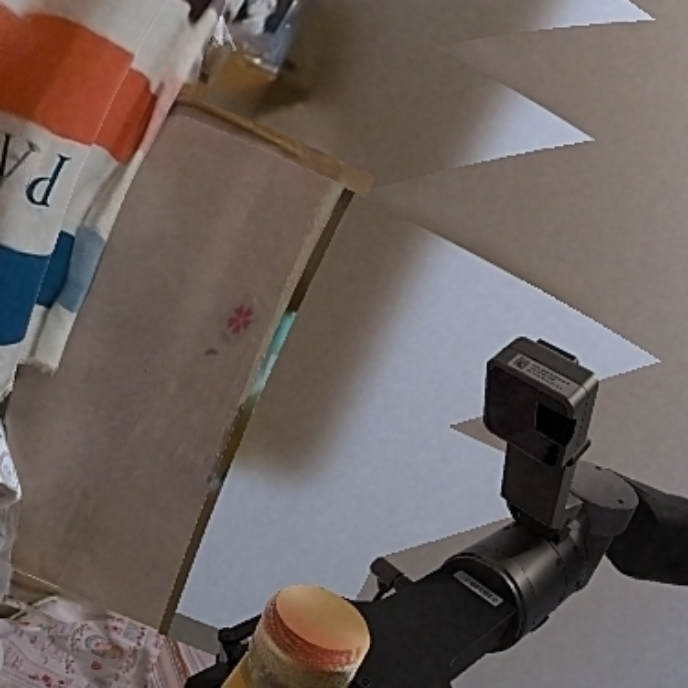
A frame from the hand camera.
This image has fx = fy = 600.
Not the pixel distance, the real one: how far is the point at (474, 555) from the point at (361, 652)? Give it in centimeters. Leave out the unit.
13.4
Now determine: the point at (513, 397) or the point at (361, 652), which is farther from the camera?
point at (513, 397)
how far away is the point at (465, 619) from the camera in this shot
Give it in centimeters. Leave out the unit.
24.4
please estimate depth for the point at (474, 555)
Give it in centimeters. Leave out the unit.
27.9
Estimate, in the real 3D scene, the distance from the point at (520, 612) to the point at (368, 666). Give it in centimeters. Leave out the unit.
9.1
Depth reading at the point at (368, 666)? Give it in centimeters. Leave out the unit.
20.7
